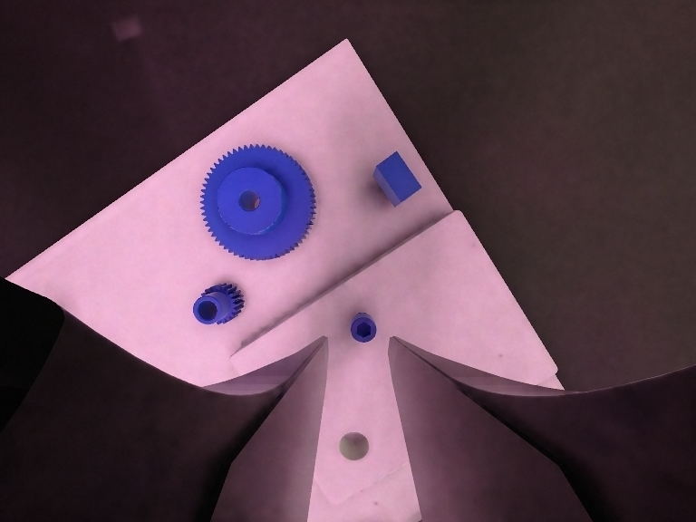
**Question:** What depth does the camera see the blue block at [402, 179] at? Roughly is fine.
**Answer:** Looks like 12 centimeters.

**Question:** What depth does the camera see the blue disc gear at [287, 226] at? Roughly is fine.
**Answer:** Looks like 14 centimeters.

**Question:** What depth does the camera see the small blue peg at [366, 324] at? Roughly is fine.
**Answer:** Looks like 13 centimeters.

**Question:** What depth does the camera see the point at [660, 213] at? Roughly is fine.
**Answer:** Looks like 15 centimeters.

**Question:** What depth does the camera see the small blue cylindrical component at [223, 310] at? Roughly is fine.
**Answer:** Looks like 13 centimeters.

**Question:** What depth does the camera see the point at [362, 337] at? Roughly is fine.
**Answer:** Looks like 12 centimeters.

